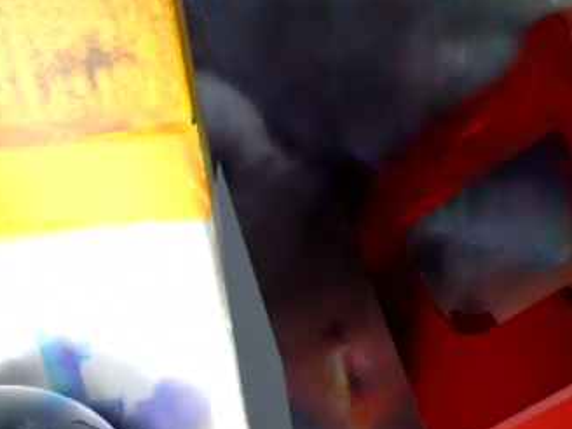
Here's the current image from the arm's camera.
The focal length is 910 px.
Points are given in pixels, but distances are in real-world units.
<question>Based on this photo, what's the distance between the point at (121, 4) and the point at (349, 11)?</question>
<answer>I get 31.9 inches.</answer>
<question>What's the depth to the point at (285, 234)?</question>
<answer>Somewhere near 46.0 inches.</answer>
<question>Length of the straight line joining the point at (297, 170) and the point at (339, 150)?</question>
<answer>My estimate is 2.2 inches.</answer>
